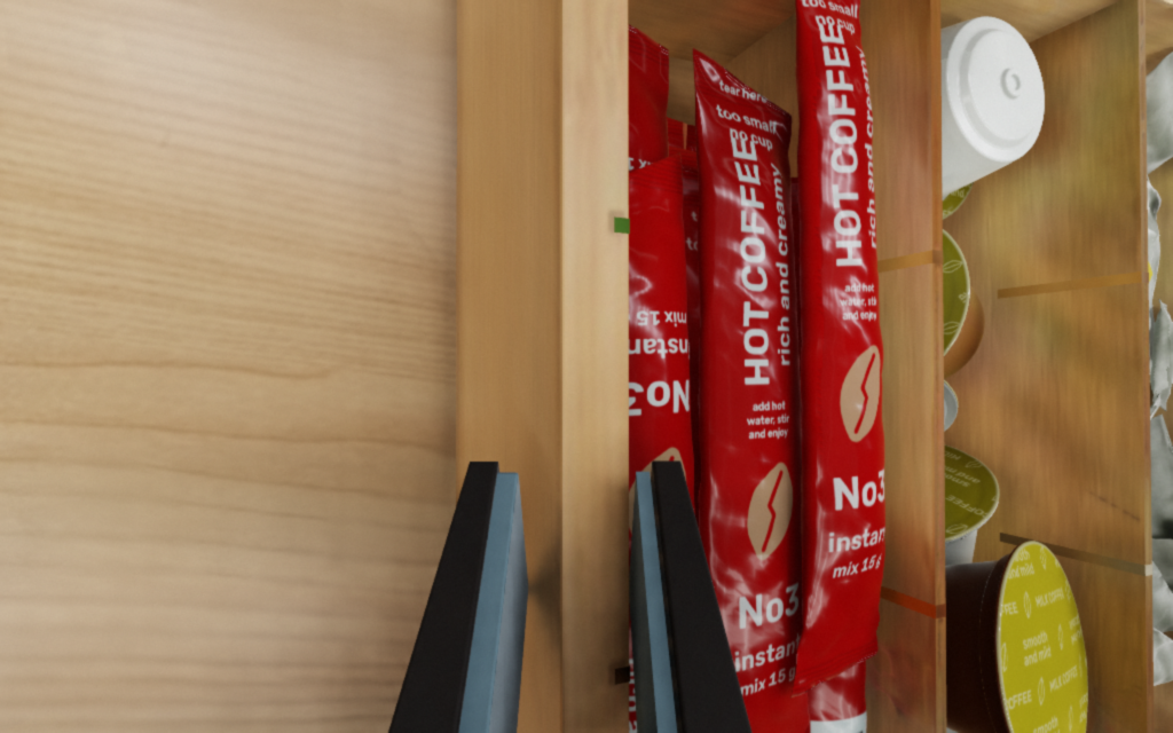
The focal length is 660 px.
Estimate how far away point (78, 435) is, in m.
0.14
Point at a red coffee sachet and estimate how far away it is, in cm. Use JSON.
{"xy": [829, 191], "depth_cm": 12.6}
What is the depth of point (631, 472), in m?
0.12
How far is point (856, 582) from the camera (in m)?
0.12
